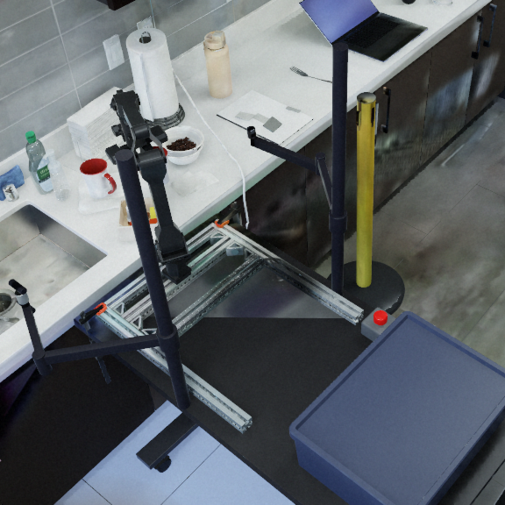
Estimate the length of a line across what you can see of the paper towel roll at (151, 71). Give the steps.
True size ~ 31.7 cm
Endpoints: (143, 28), (161, 118)
Size in the image = sqrt((161 - 143)**2 + (118 - 28)**2) = 92 px
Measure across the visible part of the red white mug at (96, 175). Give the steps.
True size ~ 13.0 cm
Endpoints: (89, 159), (106, 196)
Size in the image = sqrt((106 - 89)**2 + (196 - 159)**2) = 41 px
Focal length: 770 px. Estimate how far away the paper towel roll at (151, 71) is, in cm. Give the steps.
Distance = focal length * true size / size in the image = 770 * 31.7 / 92 = 265.3 cm
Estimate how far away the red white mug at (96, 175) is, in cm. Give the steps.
Distance = focal length * true size / size in the image = 770 * 13.0 / 41 = 244.1 cm
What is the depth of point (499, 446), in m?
1.94
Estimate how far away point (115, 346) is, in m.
1.80
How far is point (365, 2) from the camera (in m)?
3.34
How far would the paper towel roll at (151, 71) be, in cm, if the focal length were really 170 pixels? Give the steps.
Distance = focal length * true size / size in the image = 170 * 31.7 / 92 = 58.6 cm
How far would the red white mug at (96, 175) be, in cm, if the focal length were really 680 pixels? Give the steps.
Distance = focal length * true size / size in the image = 680 * 13.0 / 41 = 215.6 cm
